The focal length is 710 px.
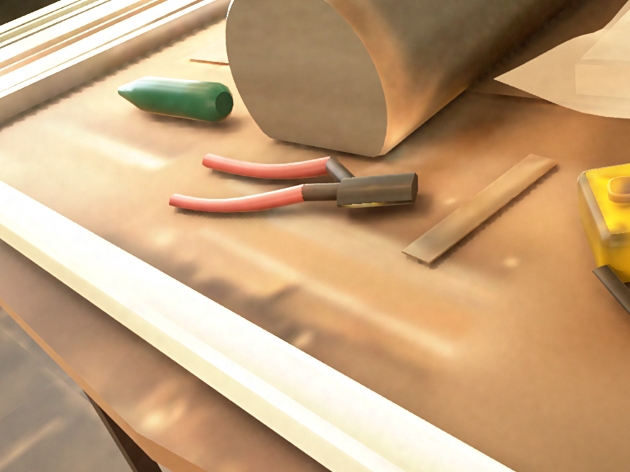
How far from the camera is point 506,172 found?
14.93 inches

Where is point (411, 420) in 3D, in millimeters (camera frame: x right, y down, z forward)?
(31, 59, 224)

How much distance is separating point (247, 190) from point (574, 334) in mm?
231

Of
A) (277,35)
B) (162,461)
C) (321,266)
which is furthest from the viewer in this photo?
(277,35)

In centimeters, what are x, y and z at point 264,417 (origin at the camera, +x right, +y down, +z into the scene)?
(-1.8, 6.7, 25.9)

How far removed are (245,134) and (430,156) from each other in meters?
0.15

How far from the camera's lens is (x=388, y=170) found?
1.377 feet

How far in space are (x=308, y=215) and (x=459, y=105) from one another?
14.3 centimetres

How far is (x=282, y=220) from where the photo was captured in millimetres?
402

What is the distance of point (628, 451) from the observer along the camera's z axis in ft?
0.74

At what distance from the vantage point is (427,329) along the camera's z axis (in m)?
0.30

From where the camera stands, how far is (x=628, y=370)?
254mm

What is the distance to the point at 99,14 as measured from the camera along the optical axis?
0.88m

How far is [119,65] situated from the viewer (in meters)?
0.74

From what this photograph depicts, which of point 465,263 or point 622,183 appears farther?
point 465,263

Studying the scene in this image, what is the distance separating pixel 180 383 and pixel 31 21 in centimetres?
80.3

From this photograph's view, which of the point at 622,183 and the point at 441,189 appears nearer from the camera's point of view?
the point at 622,183
